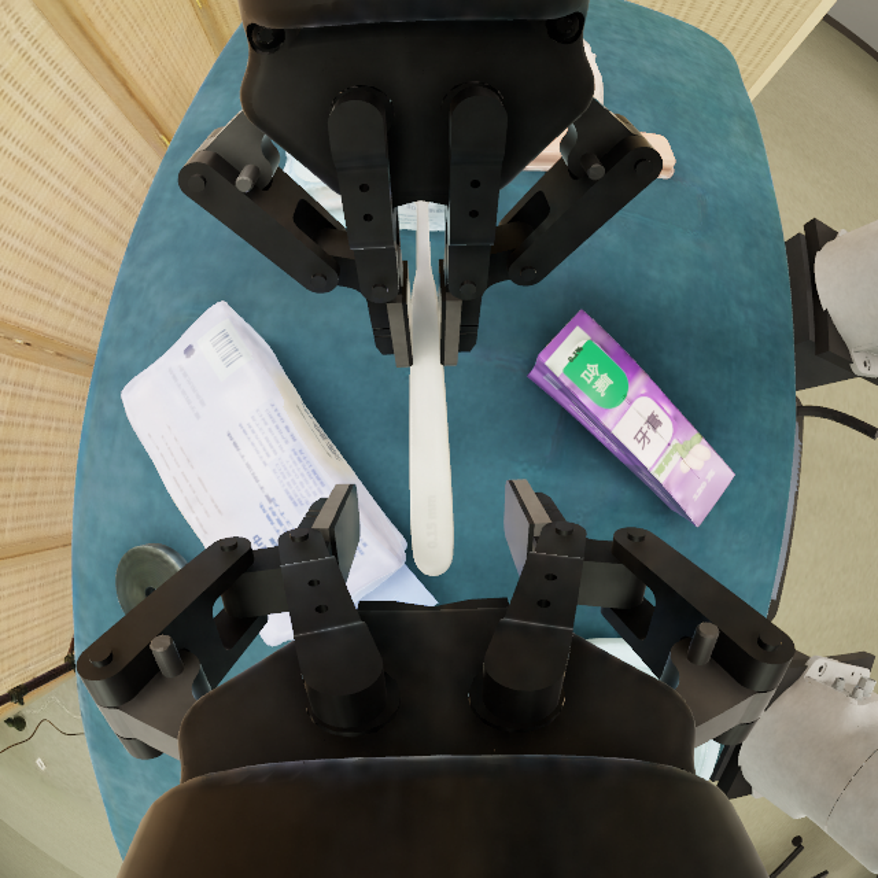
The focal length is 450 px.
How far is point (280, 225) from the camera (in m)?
0.106
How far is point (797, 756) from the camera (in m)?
0.242
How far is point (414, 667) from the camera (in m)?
0.068
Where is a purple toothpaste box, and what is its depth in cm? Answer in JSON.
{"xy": [623, 402], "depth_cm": 30.1}
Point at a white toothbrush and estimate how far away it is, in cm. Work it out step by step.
Location: (425, 376)
Endpoints: (410, 389), (444, 387)
Size in pixels = sqrt((444 - 410)^2 + (389 - 387)^2) = 34 px
Physical size: about 1.3 cm
Distance from the camera = focal length * physical size / size in pixels = 450 * 1.3 / 34 = 17.2 cm
